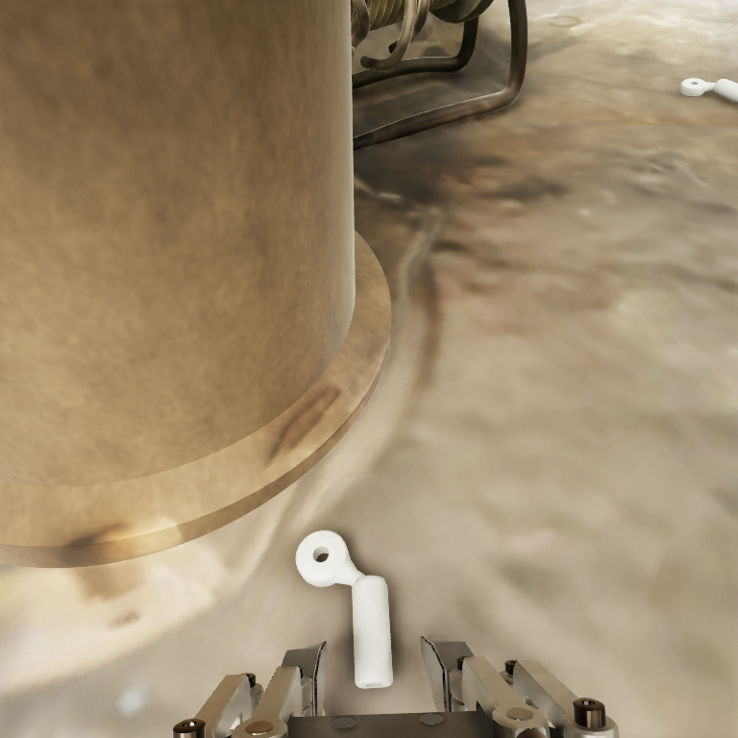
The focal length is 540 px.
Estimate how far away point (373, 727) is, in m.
0.119
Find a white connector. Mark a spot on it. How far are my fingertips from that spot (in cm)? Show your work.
Where the fingertips would meet: at (373, 646), depth ≈ 21.2 cm
White connector: at (338, 567), depth ≈ 22.9 cm
Ahead = object depth - fingertip depth = 22.9 - 21.2 = 1.7 cm
Right of the fingertips ≈ -1.5 cm
Down from the fingertips ≈ -2.5 cm
Total distance = √(ahead² + right² + down²) = √(1.7² + (-1.5)² + (-2.5)²) = 3.4 cm
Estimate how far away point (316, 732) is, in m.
0.117
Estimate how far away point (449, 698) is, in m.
0.155
